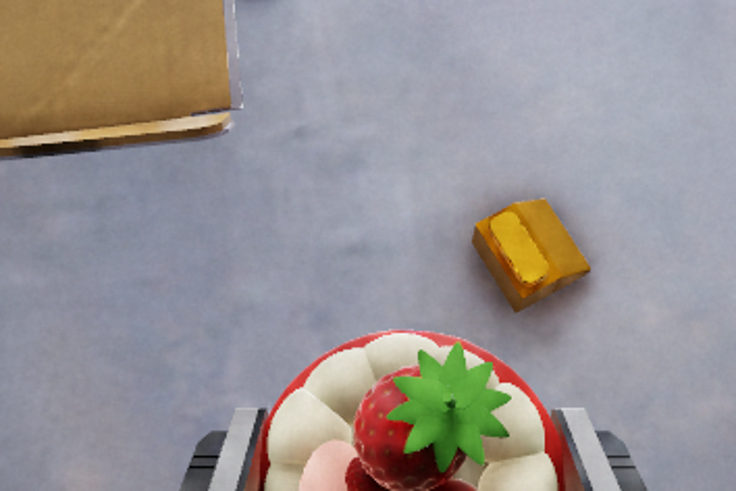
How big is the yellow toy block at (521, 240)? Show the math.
Real size ≈ 3.6 cm
Edge pixels: (503, 210), (554, 293)
Size in pixels = √((554 - 503)² + (293 - 210)²) = 97 px
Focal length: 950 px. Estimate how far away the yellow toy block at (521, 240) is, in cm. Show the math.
Depth = focal length × real size / size in pixels = 950 × 3.6 / 97 = 35.3 cm
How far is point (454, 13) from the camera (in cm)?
39.0
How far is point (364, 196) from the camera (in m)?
0.360
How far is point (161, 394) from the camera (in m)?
0.333
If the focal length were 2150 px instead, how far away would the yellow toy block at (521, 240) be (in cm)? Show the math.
Depth = focal length × real size / size in pixels = 2150 × 3.6 / 97 = 79.8 cm
